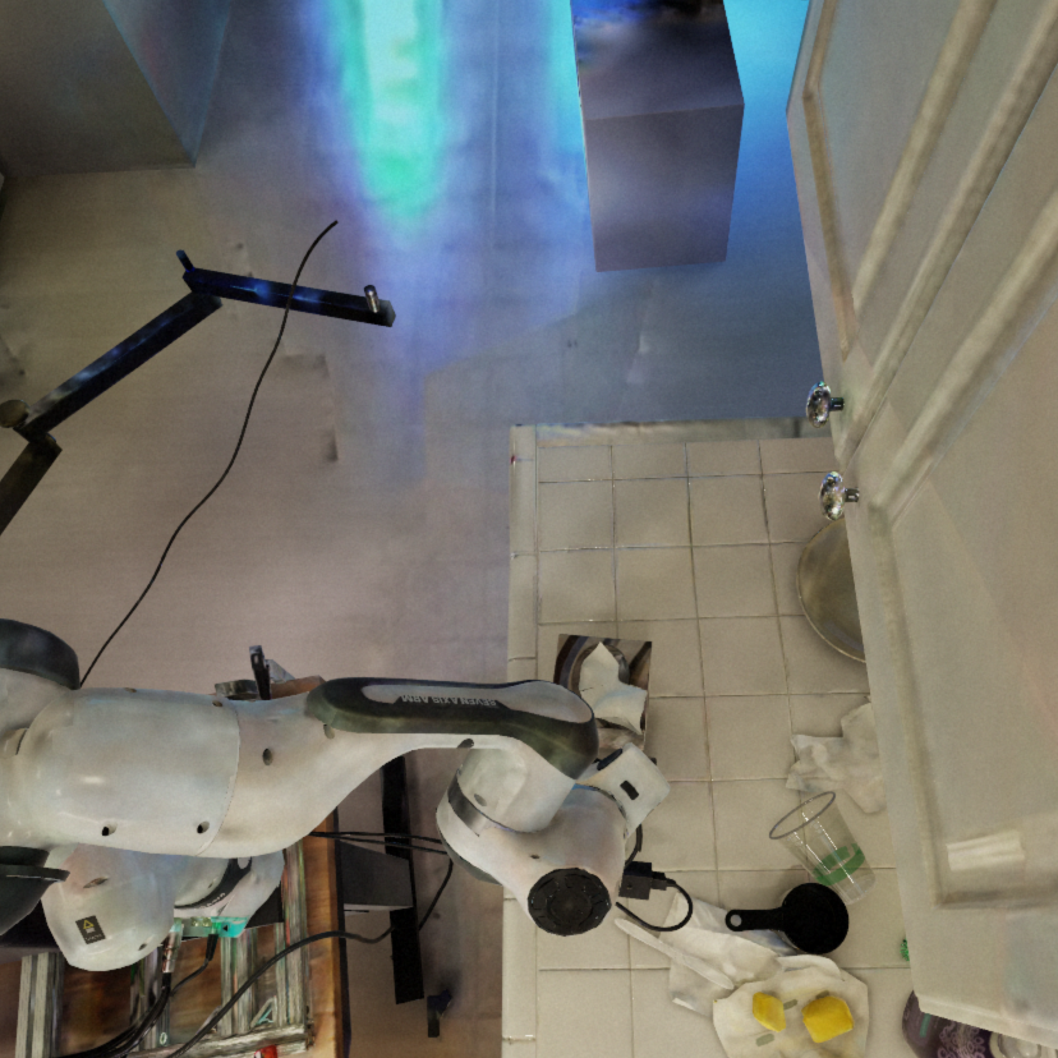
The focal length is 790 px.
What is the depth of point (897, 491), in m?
0.502
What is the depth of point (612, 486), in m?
1.167
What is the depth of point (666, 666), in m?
1.067
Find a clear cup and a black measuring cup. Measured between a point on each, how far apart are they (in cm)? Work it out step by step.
Clear cup: at (841, 866), depth ≈ 90.6 cm
Black measuring cup: at (814, 932), depth ≈ 94.2 cm
Gap across the image ≈ 9.1 cm
Depth gap = 94.2 - 90.6 = 3.6 cm
Total distance = √(gap across the image² + depth gap²) = √(9.1² + 3.6²) = 9.8 cm
